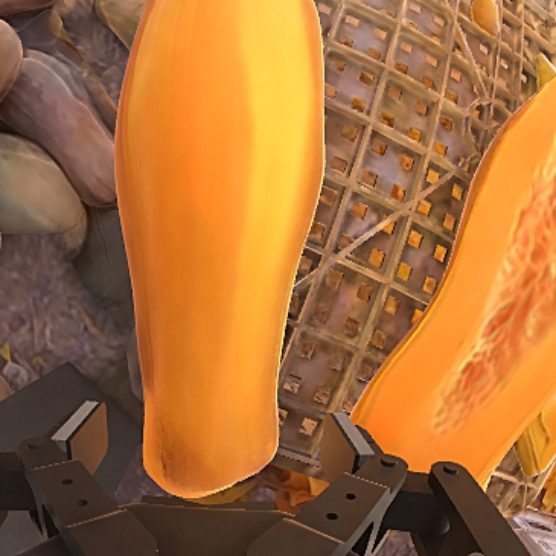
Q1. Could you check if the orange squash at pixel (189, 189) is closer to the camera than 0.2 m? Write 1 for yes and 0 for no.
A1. 1

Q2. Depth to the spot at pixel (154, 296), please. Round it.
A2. 0.16 m

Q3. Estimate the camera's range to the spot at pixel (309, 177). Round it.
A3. 0.18 m

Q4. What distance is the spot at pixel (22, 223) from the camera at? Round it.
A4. 0.38 m

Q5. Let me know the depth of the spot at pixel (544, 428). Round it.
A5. 0.23 m

